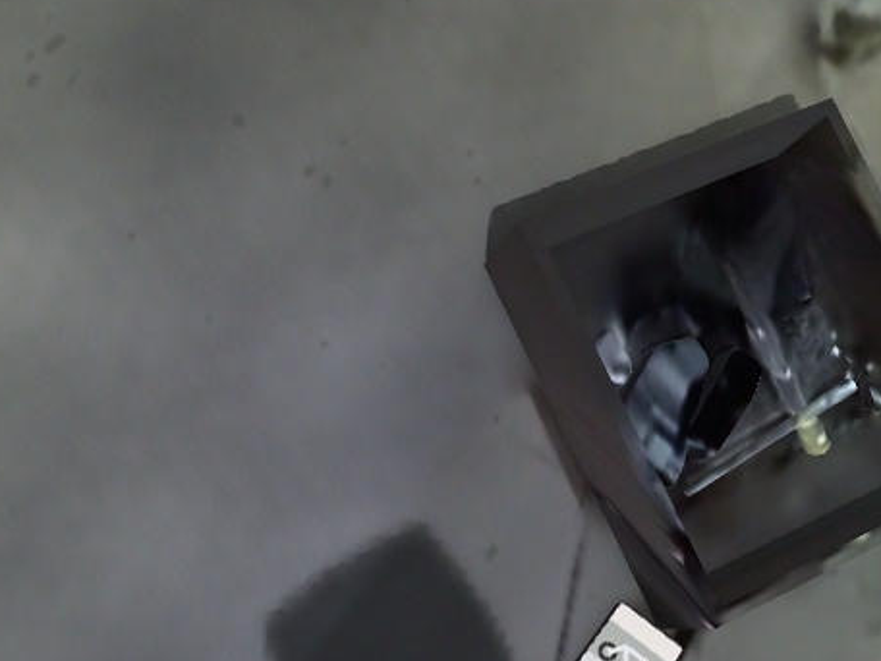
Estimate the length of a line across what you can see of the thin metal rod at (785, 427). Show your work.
True size: about 17.0 cm
Edges: (686, 494), (853, 382)
Apparent size = sqrt((853 - 686)^2 + (494 - 382)^2) = 201 px
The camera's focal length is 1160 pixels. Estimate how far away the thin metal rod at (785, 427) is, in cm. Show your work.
Distance from the camera = focal length * true size / apparent size = 1160 * 17.0 / 201 = 98.1 cm
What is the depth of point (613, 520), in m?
0.943
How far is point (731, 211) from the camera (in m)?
1.002
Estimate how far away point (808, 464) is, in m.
0.973
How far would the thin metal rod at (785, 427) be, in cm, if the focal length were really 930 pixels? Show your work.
Distance from the camera = focal length * true size / apparent size = 930 * 17.0 / 201 = 78.7 cm
